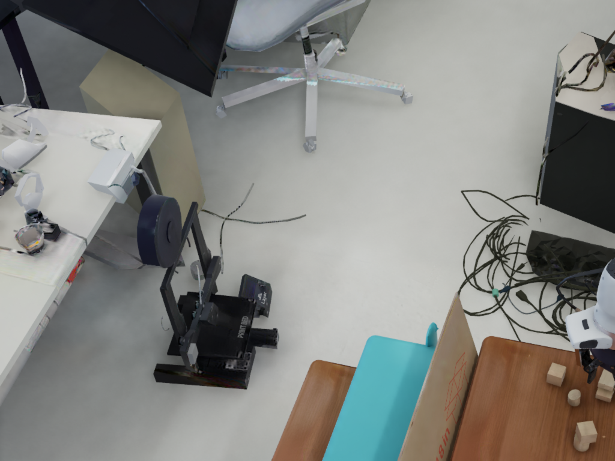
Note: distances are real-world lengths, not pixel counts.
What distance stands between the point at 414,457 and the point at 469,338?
0.354 meters

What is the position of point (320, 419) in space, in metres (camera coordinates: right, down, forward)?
(0.028, 0.413, 2.132)

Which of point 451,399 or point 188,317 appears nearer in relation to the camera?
point 451,399

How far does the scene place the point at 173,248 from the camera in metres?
2.669

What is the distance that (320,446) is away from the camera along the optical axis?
2.083 meters

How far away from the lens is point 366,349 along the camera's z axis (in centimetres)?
208.7

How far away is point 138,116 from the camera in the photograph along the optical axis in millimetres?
3170

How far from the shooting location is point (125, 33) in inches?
121.59

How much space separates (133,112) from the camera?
10.463ft

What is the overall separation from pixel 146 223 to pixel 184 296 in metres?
0.703

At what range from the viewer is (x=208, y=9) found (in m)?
3.133

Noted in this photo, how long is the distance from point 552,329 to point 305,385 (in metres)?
1.091

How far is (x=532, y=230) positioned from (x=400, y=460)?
5.632 ft

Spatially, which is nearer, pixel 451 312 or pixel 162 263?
pixel 451 312

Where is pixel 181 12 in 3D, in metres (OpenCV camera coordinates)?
(-0.404, -0.698, 3.118)

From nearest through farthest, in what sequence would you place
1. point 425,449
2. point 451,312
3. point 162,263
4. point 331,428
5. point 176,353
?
point 425,449 < point 451,312 < point 331,428 < point 162,263 < point 176,353

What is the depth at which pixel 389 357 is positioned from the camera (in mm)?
2061
